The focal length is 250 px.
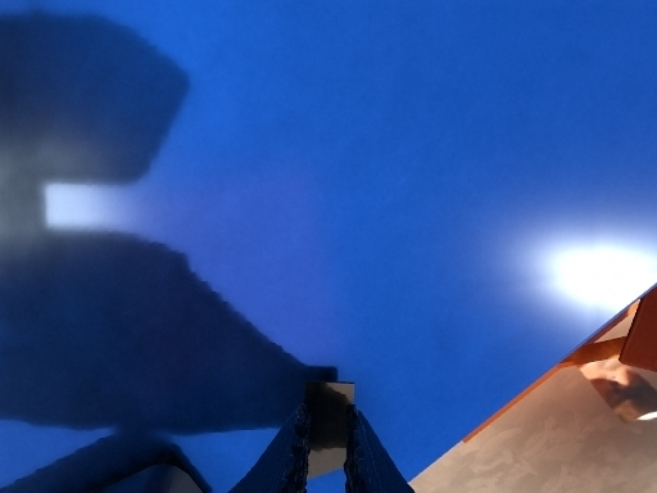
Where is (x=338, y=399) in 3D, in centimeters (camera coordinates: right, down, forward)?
(0.3, 5.0, 8.2)

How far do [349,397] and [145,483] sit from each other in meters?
0.071

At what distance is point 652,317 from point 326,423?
2.847ft

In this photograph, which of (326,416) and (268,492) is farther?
(326,416)

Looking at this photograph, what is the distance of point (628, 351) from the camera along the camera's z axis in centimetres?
54.8

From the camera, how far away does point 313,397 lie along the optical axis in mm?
82

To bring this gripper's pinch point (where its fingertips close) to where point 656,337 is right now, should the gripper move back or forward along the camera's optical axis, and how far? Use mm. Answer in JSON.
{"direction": "forward", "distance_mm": 445}

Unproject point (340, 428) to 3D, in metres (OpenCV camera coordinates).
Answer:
(0.004, 0.061, 0.084)

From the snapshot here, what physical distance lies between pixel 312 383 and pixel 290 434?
0.058 ft

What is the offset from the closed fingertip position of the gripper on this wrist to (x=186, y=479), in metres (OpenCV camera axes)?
(-0.049, 0.020, 0.001)

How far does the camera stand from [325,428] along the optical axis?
84mm

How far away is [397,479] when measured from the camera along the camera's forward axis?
0.163 ft

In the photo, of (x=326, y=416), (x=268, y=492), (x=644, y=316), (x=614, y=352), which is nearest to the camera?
(x=268, y=492)

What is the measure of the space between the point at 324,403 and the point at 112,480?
0.313ft

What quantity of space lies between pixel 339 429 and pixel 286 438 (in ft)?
0.095

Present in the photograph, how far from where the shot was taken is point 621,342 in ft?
3.091

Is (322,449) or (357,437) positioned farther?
(322,449)

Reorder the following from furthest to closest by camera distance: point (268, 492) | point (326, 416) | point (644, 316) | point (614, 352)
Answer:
point (614, 352), point (644, 316), point (326, 416), point (268, 492)

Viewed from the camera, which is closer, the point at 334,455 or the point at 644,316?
the point at 334,455

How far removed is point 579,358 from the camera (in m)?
1.008

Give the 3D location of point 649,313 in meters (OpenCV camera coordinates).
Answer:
(0.726, 0.152, 0.564)

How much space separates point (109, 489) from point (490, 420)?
151.0 centimetres

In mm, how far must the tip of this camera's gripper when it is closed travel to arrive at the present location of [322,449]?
10

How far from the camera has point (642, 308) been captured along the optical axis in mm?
581

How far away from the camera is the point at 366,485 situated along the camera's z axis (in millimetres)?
48

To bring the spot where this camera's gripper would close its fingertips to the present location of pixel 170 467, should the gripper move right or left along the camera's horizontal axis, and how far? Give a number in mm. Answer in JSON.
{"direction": "left", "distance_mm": 54}

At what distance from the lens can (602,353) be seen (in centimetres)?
96.3
